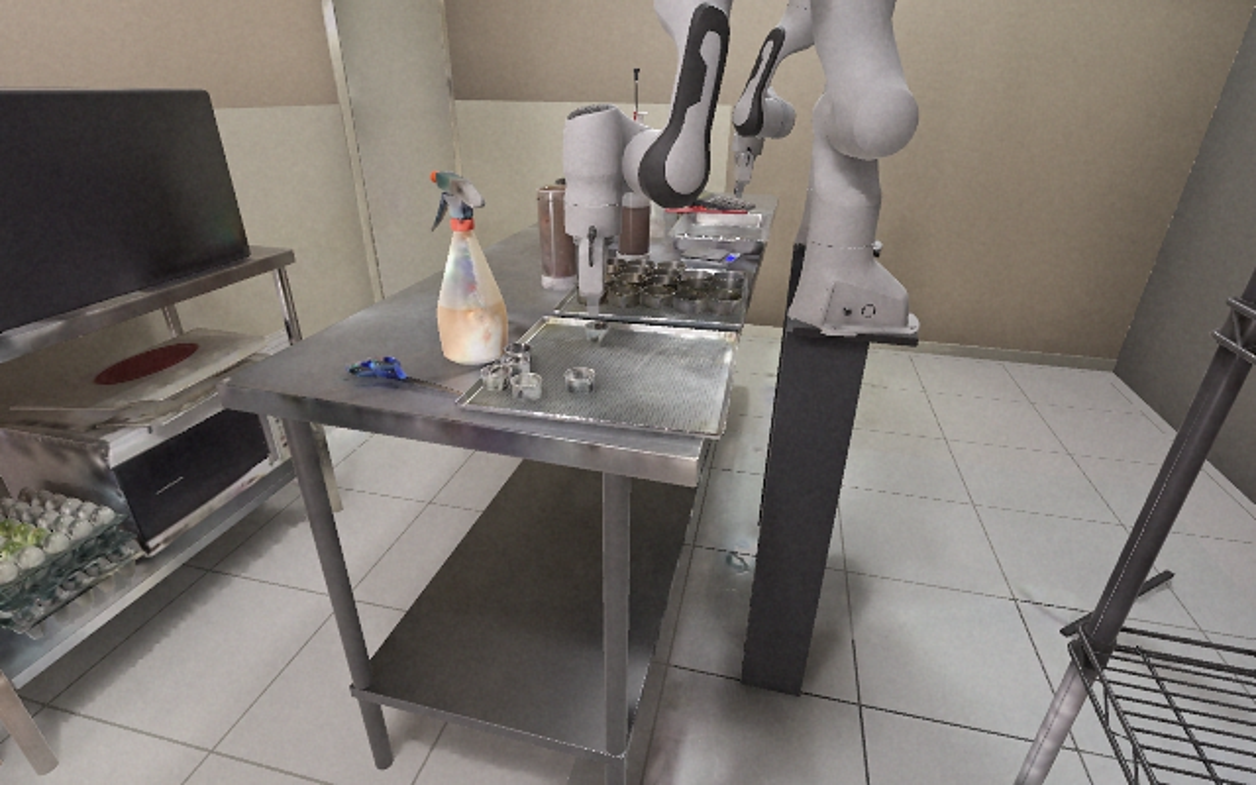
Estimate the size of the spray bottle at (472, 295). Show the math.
Physical size ≈ 19.7 cm
Edges: (472, 230), (472, 364)
Size in the image = 364 − 230 = 134 px
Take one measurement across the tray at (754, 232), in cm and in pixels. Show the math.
Physical size ≈ 28.2 cm
Edges: (669, 232), (768, 234)
Size in the image = √((768 − 669)² + (234 − 232)²) = 99 px
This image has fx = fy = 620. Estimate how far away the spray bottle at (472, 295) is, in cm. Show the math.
Distance from the camera = focal length × physical size ÷ size in the image = 620 × 19.7 ÷ 134 = 91.1 cm
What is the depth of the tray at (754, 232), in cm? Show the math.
Distance from the camera = focal length × physical size ÷ size in the image = 620 × 28.2 ÷ 99 = 176.6 cm
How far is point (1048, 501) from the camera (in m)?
2.174
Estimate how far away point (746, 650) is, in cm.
144.4
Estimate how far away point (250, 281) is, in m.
2.263
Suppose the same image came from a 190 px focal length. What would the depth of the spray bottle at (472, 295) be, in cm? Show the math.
Distance from the camera = focal length × physical size ÷ size in the image = 190 × 19.7 ÷ 134 = 27.9 cm
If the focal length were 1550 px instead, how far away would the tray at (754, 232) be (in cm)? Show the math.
Distance from the camera = focal length × physical size ÷ size in the image = 1550 × 28.2 ÷ 99 = 441.5 cm
